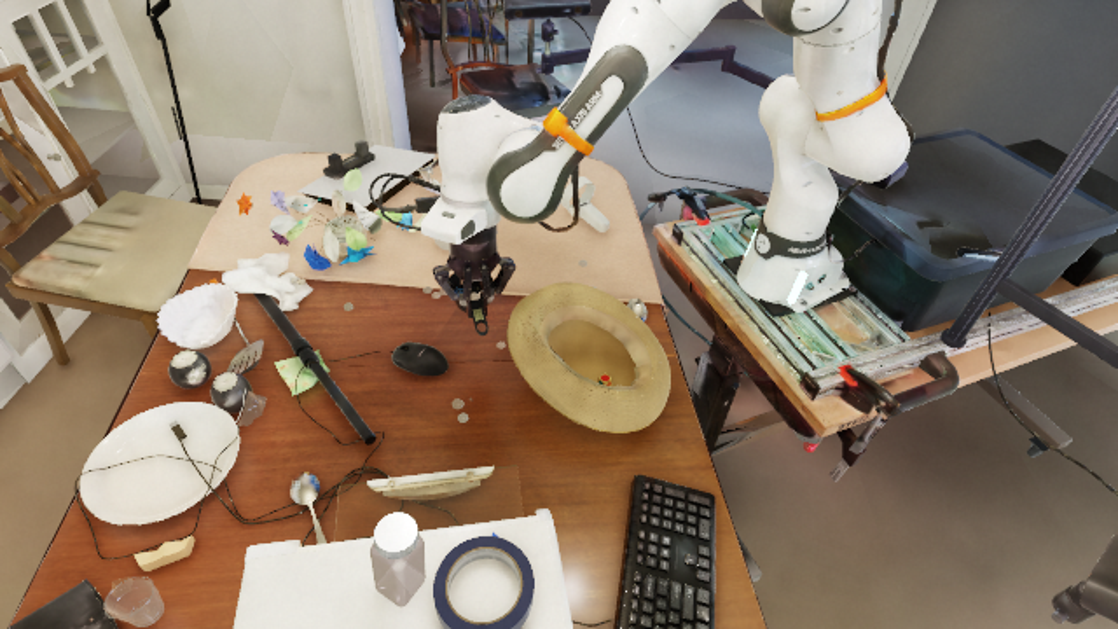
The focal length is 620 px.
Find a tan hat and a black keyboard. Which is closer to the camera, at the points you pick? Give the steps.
Tan hat: at (584, 346), depth ≈ 120.8 cm
Black keyboard: at (685, 563), depth ≈ 90.4 cm
Comparison: 90.4 < 120.8
Closer: black keyboard
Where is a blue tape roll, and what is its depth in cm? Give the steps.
Location: (500, 547)
Edge pixels: (433, 580), (534, 580)
Size in pixels = 534 − 433 = 101 px
Physical size ≈ 10.7 cm
Distance from the camera = focal length × physical size / size in pixels = 620 × 10.7 / 101 = 65.7 cm
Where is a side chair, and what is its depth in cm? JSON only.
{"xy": [135, 269], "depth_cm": 181.6}
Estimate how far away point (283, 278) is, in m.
1.302
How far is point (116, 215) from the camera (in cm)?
198.9
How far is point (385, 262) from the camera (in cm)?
138.0
